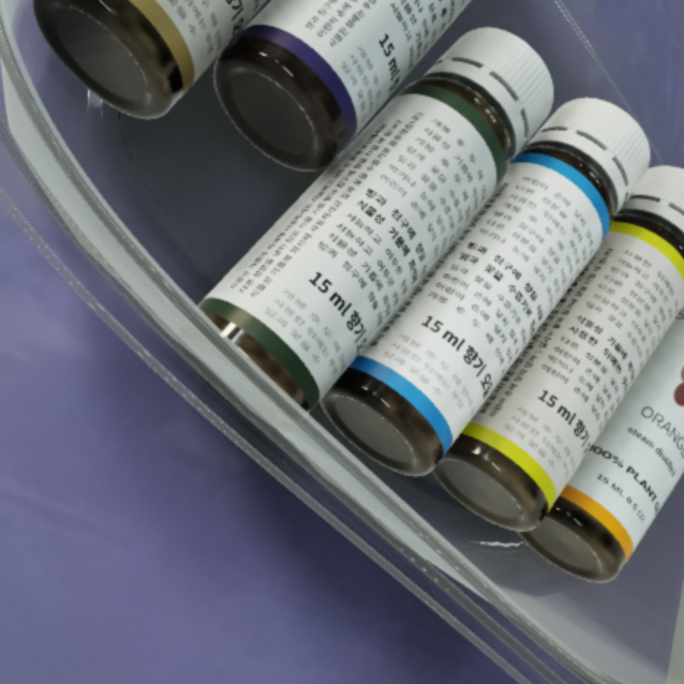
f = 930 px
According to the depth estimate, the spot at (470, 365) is 0.150 m from the camera.
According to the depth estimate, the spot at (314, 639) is 0.164 m from the camera.
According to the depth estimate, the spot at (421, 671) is 0.176 m from the camera.
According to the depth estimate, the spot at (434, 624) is 0.178 m from the camera.
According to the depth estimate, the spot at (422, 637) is 0.177 m from the camera.
